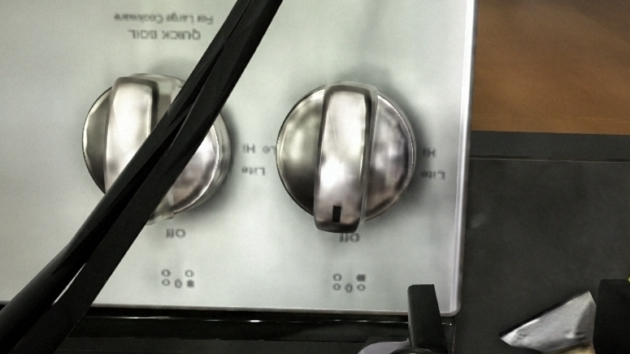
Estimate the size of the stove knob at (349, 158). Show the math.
Physical span ≈ 5.0 cm
Endpoints: (306, 93), (385, 211)
Span in the image = √((385 - 306)² + (211 - 93)²) = 142 px
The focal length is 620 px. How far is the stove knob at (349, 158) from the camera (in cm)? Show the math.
Distance = focal length · physical span / span in the image = 620 · 5.0 / 142 = 21.8 cm
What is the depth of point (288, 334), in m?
0.266
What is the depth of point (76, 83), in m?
0.232
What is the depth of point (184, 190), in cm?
22.4
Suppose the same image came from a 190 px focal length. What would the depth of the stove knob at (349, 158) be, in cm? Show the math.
Distance = focal length · physical span / span in the image = 190 · 5.0 / 142 = 6.7 cm
